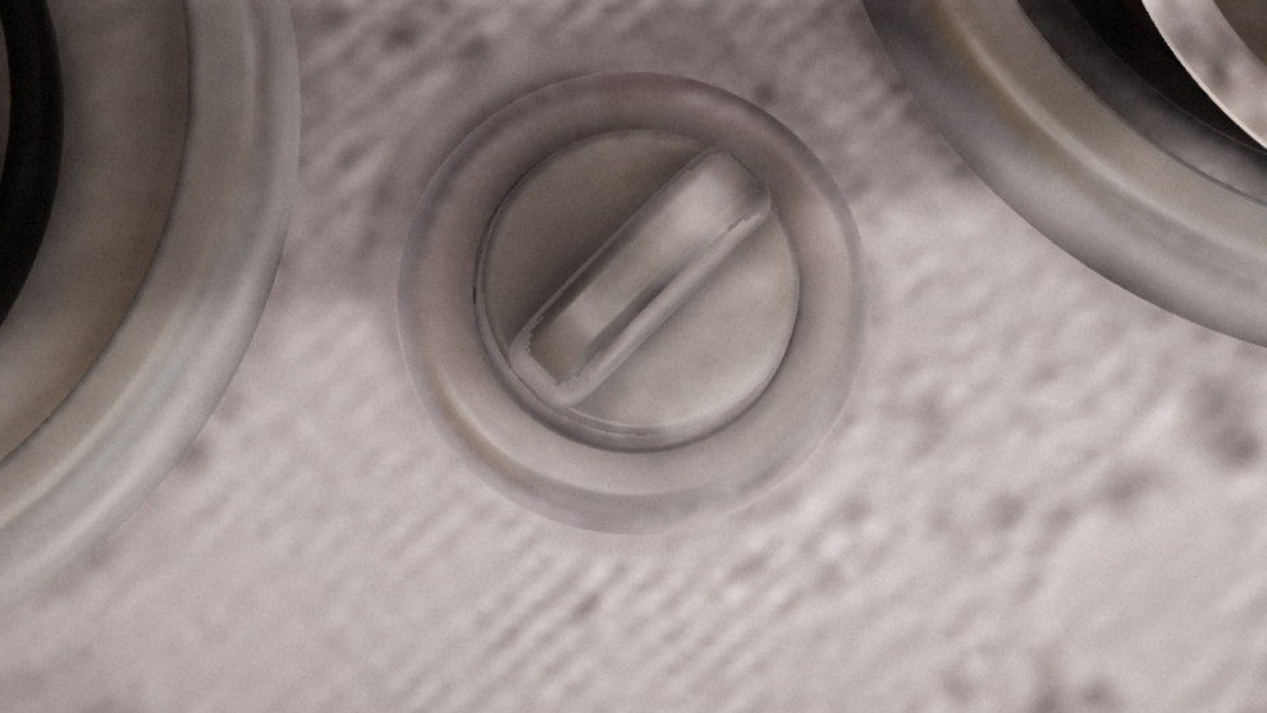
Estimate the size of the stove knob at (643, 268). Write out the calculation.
Real size ≈ 3.6 cm
Endpoints: (593, 445), (681, 136)
Size in pixels = √((681 − 593)² + (445 − 136)²) = 321 px
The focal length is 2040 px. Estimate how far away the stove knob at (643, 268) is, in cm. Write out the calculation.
Depth = focal length × real size ÷ size in pixels = 2040 × 3.6 ÷ 321 = 22.9 cm
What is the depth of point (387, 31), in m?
0.24
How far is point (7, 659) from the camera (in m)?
0.23
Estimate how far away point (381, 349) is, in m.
0.23
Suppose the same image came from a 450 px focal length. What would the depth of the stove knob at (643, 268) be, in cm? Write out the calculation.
Depth = focal length × real size ÷ size in pixels = 450 × 3.6 ÷ 321 = 5.0 cm
